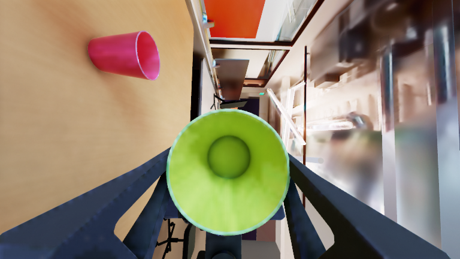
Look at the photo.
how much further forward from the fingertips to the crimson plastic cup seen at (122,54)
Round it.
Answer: 6 inches
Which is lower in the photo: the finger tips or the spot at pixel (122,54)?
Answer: The finger tips
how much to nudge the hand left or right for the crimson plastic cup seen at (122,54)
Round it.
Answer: Left: 6 inches
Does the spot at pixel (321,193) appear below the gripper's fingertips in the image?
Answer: Yes
